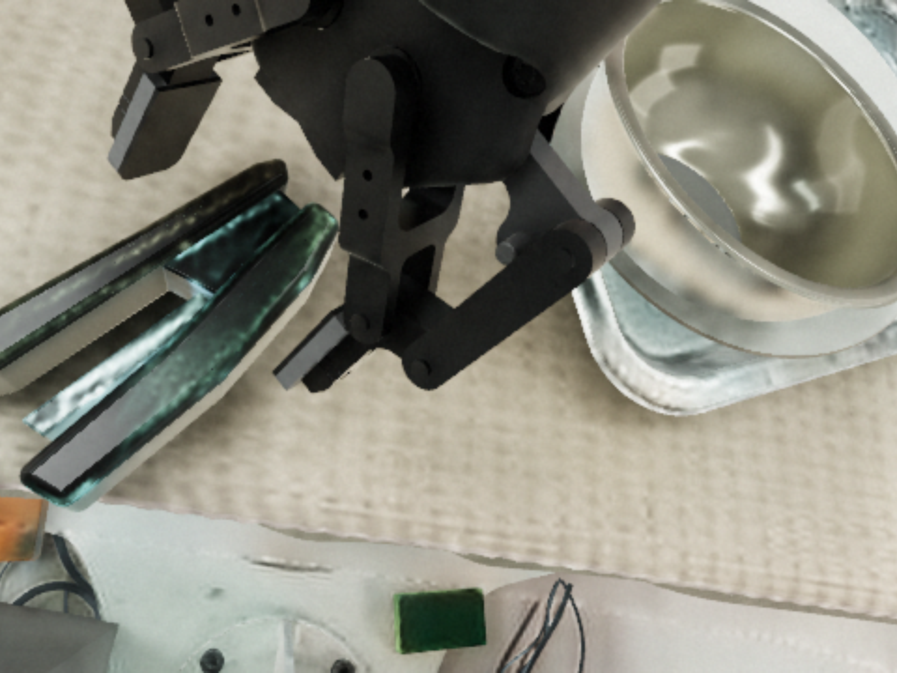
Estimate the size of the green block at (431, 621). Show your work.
Real span ≈ 11.4 cm
Opposite edges: (394, 624), (485, 617)
Span in the image = √((485 − 394)² + (624 − 617)²) = 91 px
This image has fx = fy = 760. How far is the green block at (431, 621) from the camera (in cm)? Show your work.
Depth = focal length × real span / span in the image = 760 × 11.4 / 91 = 95.2 cm
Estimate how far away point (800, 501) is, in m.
0.294
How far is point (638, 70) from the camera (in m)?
0.298
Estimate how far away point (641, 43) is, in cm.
28.8
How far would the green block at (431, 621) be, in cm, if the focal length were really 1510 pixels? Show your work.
Depth = focal length × real span / span in the image = 1510 × 11.4 / 91 = 189.2 cm
